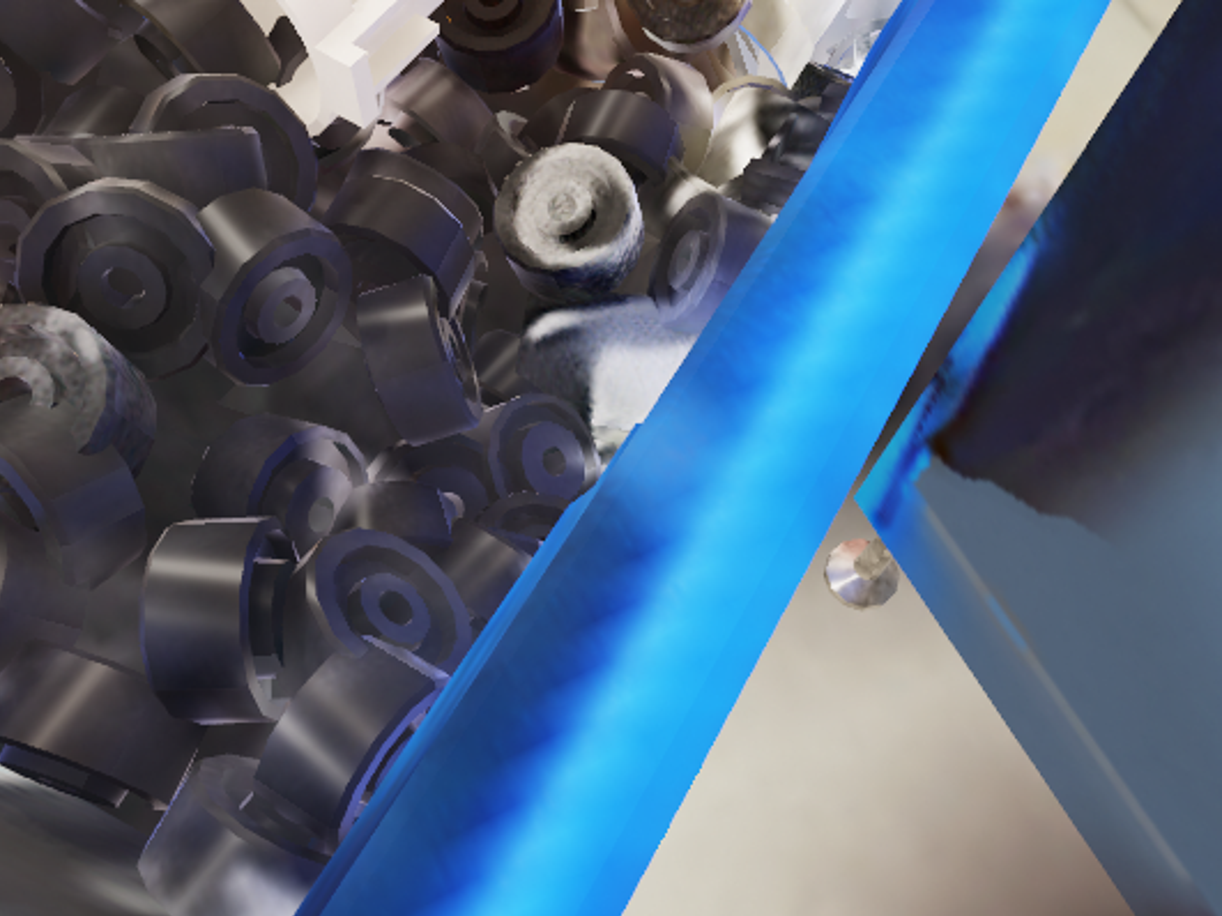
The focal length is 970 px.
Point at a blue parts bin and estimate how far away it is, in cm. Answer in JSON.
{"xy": [567, 838], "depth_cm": 7.1}
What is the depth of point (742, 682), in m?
0.079
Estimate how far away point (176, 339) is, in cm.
14.7
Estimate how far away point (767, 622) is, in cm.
8.1
